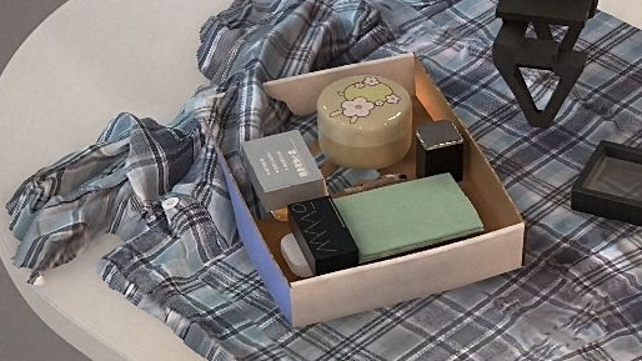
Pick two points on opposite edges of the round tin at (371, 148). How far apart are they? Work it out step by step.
True span ≈ 6.9 cm
Endpoints: (321, 151), (409, 146)
Span in the image = √((409 - 321)² + (151 - 146)²) = 88 px
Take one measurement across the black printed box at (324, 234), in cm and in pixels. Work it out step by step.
True span ≈ 3.8 cm
Endpoints: (299, 247), (345, 224)
Span in the image = √((345 - 299)² + (247 - 224)²) = 51 px
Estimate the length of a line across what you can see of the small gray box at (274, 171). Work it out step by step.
True span ≈ 5.1 cm
Endpoints: (250, 179), (314, 160)
Span in the image = √((314 - 250)² + (179 - 160)²) = 67 px
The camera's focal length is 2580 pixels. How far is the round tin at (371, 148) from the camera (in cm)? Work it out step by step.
Distance from the camera = focal length · true span / span in the image = 2580 · 6.9 / 88 = 202.3 cm
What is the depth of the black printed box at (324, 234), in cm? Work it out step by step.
Distance from the camera = focal length · true span / span in the image = 2580 · 3.8 / 51 = 192.2 cm
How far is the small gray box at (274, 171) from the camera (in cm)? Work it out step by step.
Distance from the camera = focal length · true span / span in the image = 2580 · 5.1 / 67 = 196.4 cm
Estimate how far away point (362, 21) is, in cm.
217.4
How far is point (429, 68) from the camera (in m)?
2.14
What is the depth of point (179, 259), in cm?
191.7
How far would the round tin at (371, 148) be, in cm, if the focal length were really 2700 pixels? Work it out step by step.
Distance from the camera = focal length · true span / span in the image = 2700 · 6.9 / 88 = 211.7 cm
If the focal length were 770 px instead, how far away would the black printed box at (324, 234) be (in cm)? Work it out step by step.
Distance from the camera = focal length · true span / span in the image = 770 · 3.8 / 51 = 57.4 cm
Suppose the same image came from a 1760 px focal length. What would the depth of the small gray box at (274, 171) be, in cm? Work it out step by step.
Distance from the camera = focal length · true span / span in the image = 1760 · 5.1 / 67 = 134.0 cm
